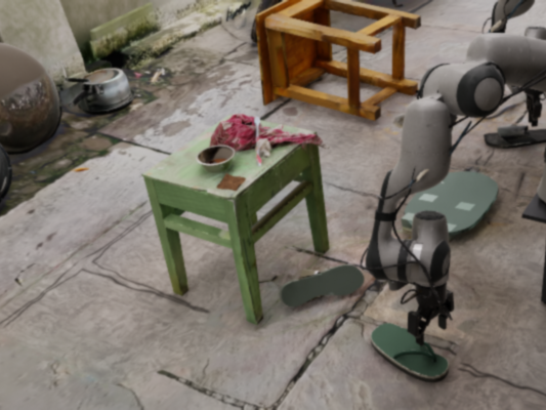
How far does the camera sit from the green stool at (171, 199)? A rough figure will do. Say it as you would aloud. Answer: two hundred five centimetres
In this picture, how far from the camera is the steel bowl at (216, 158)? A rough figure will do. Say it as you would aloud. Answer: two hundred seven centimetres
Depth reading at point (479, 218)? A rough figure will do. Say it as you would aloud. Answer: two hundred thirty-four centimetres
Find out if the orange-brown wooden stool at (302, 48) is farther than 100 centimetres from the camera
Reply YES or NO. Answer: YES
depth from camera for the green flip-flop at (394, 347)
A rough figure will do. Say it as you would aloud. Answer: one hundred ninety-three centimetres
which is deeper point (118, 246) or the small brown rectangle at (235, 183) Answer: point (118, 246)
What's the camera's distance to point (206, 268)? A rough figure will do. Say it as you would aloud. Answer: two hundred thirty-eight centimetres
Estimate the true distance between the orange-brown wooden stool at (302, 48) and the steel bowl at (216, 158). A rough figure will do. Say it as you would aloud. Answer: one hundred fifty-one centimetres
